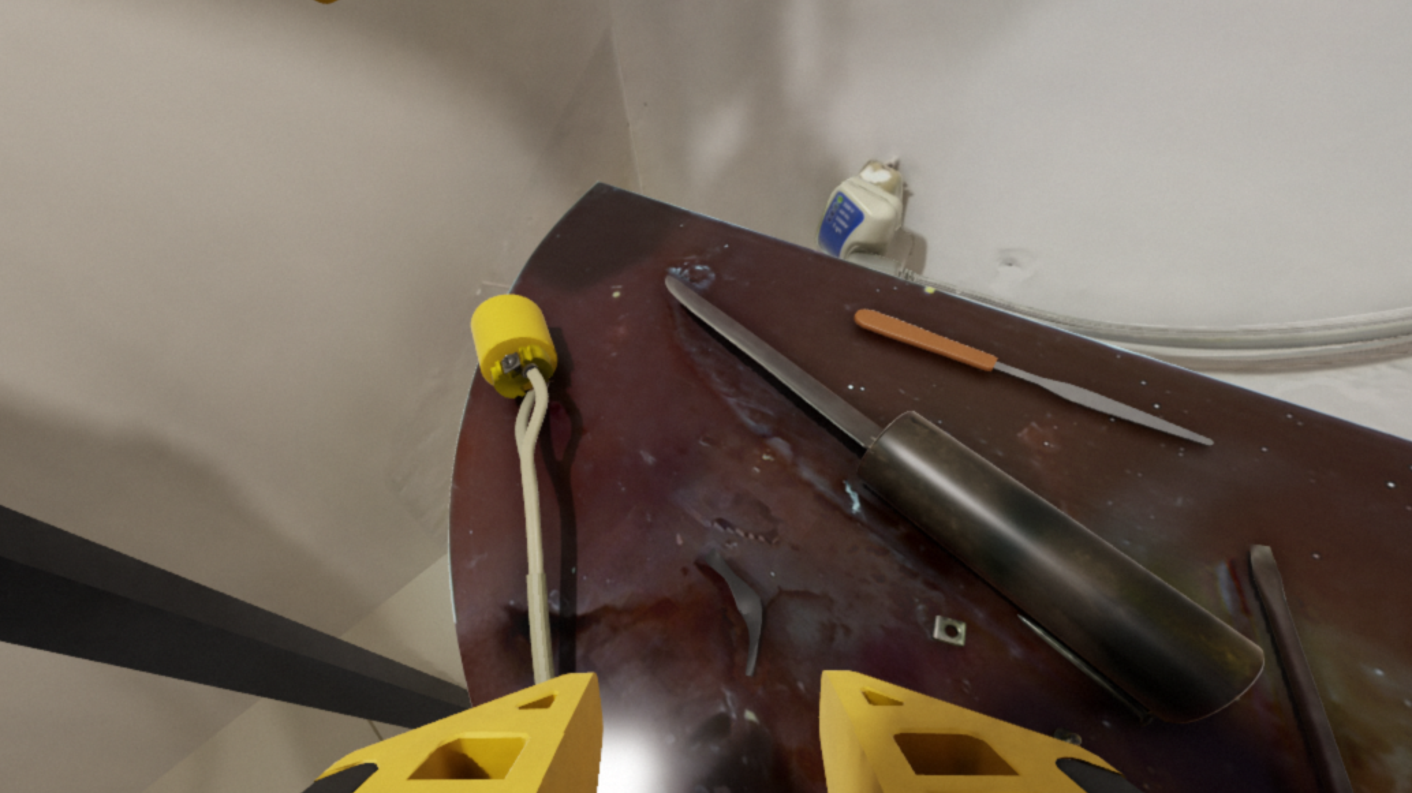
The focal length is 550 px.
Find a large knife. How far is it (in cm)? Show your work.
Location: (949, 492)
Edge pixels: (924, 531), (977, 454)
Apparent size = √((977 - 924)² + (531 - 454)²) = 93 px
Actual size ≈ 2.9 cm
Depth = focal length · actual size / apparent size = 550 · 2.9 / 93 = 17.2 cm
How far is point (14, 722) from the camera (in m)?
0.553
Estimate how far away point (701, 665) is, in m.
0.174
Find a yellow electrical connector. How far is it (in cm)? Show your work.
Location: (507, 325)
Edge pixels: (478, 356), (548, 333)
Apparent size = √((548 - 478)² + (356 - 333)²) = 74 px
Actual size ≈ 3.0 cm
Depth = focal length · actual size / apparent size = 550 · 3.0 / 74 = 22.3 cm
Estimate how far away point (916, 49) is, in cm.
37.5
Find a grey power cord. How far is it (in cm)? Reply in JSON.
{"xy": [1221, 330], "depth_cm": 32.2}
